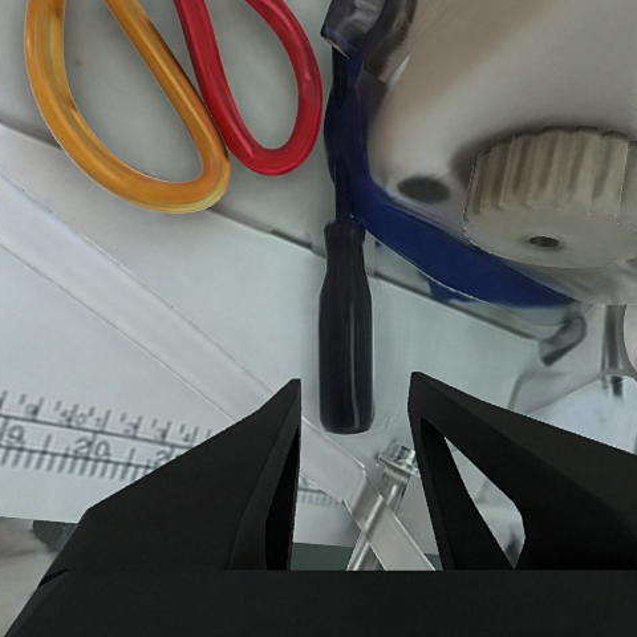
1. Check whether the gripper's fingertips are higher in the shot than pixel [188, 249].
No.
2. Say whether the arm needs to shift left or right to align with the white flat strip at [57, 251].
Left.
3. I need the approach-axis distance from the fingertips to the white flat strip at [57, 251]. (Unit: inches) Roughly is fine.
~1 in.
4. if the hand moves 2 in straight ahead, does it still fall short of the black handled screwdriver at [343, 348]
No.
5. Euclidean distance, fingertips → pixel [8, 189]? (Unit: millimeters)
~126 mm.
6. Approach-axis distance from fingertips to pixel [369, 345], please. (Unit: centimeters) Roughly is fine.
~3 cm.
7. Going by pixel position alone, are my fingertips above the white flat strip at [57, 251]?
No.
